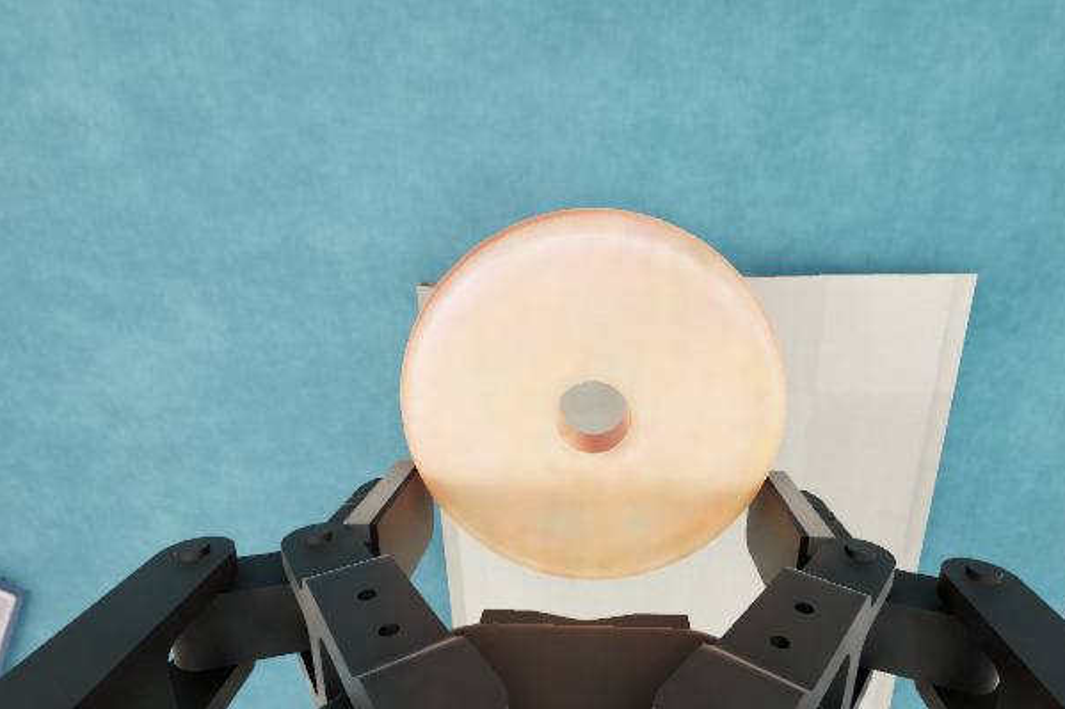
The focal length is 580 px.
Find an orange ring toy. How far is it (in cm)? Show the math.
Pixel: (671, 347)
Edge pixels: (400, 394), (785, 394)
Size in the image = 785 - 400 = 385 px
Real size ≈ 8.5 cm
Depth = focal length · real size / size in the image = 580 · 8.5 / 385 = 12.8 cm
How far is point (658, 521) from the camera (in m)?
0.138
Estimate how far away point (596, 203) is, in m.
0.227
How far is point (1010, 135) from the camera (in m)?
0.217
